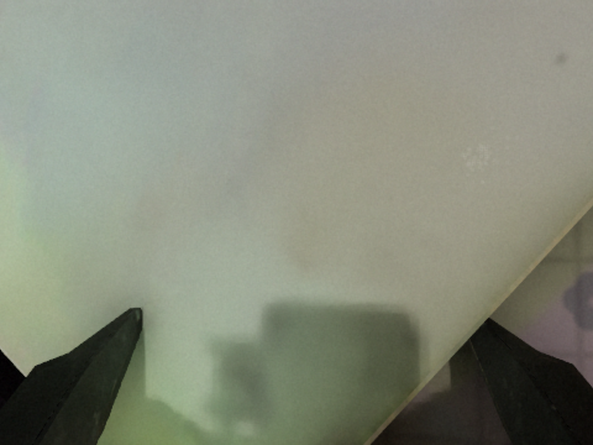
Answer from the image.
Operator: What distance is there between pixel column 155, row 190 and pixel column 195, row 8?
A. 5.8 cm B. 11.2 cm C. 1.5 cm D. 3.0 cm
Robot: A
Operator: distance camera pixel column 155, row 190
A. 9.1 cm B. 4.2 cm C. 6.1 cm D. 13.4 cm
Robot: D
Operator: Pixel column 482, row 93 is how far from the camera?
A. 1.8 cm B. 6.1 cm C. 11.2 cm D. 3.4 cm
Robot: C
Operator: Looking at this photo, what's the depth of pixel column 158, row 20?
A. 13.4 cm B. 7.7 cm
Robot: A
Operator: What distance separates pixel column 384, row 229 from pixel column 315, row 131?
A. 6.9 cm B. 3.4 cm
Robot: B
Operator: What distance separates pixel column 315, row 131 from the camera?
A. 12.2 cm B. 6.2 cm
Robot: A
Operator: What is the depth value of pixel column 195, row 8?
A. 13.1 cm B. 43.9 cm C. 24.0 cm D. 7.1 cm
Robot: A
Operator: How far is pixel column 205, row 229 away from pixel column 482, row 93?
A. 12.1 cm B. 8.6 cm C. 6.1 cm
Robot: B
